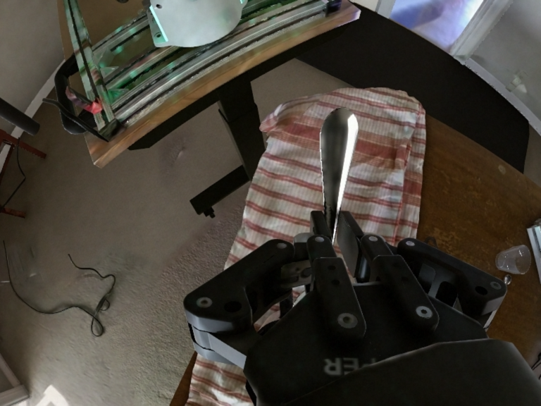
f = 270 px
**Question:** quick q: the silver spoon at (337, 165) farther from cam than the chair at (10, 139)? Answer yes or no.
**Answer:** No.

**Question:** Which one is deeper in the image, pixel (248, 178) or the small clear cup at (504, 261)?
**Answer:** Pixel (248, 178) is the farther one.

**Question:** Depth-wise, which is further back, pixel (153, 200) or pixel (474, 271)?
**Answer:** Pixel (153, 200) is deeper.

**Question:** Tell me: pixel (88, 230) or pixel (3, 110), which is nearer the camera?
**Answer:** Pixel (3, 110) sits closer.

